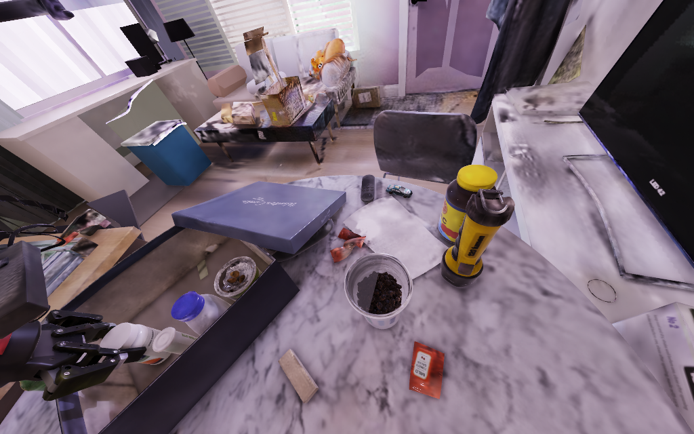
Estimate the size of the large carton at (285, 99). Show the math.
Actual size ≈ 36.2 cm
Opposite edges: (277, 81), (294, 119)
Apparent size = √((294 − 277)² + (119 − 81)²) = 42 px
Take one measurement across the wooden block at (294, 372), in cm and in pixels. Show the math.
Actual size ≈ 7.6 cm
Opposite edges: (283, 355), (311, 396)
Apparent size = √((311 − 283)² + (396 − 355)²) = 50 px
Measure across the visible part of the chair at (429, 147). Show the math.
Actual size ≈ 40.7 cm
Opposite edges: (374, 145), (475, 149)
Apparent size = √((475 − 374)² + (149 − 145)²) = 101 px
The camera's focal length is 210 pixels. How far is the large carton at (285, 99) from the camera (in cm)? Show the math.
Distance = focal length × actual size / apparent size = 210 × 36.2 / 42 = 181.0 cm
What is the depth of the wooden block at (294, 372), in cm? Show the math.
Distance = focal length × actual size / apparent size = 210 × 7.6 / 50 = 31.9 cm
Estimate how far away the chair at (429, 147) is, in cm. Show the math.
Distance = focal length × actual size / apparent size = 210 × 40.7 / 101 = 84.6 cm
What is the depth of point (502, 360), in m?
0.32
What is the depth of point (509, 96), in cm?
106.6
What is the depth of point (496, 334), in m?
0.34
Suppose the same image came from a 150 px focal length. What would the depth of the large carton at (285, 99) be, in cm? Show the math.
Distance = focal length × actual size / apparent size = 150 × 36.2 / 42 = 129.3 cm
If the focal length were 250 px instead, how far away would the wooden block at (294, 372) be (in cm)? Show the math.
Distance = focal length × actual size / apparent size = 250 × 7.6 / 50 = 38.0 cm
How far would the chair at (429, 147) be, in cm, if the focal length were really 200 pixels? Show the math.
Distance = focal length × actual size / apparent size = 200 × 40.7 / 101 = 80.6 cm
